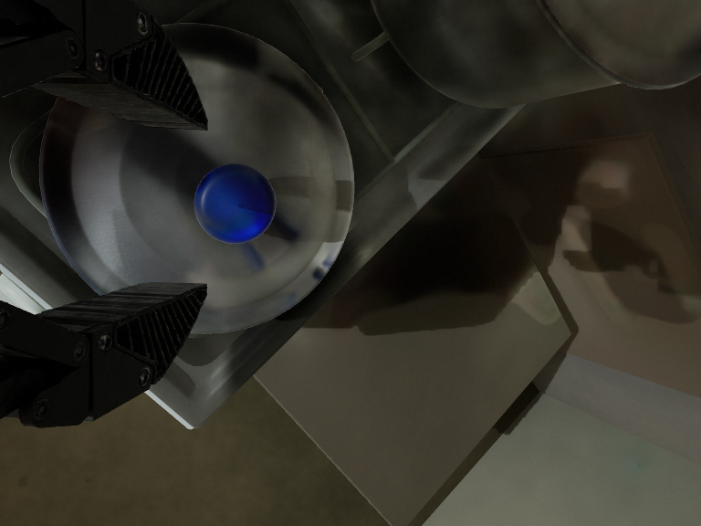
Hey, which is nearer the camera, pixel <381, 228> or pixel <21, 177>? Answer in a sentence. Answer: Measured from the camera, the closer of pixel <381, 228> and pixel <21, 177> is pixel <21, 177>.
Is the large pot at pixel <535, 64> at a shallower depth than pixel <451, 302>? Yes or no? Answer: Yes.
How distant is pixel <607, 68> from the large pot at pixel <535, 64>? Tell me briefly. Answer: Straight-line distance, the large pot at pixel <535, 64> to pixel <607, 68>: 4.0cm.
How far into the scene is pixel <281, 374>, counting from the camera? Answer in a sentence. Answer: The estimated depth of pixel <281, 374> from the camera is 70.6cm.
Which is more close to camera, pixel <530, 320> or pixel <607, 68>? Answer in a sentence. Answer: Of pixel <530, 320> and pixel <607, 68>, nearest the camera position is pixel <607, 68>.
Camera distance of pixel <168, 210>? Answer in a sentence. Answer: The depth of pixel <168, 210> is 25.0cm.
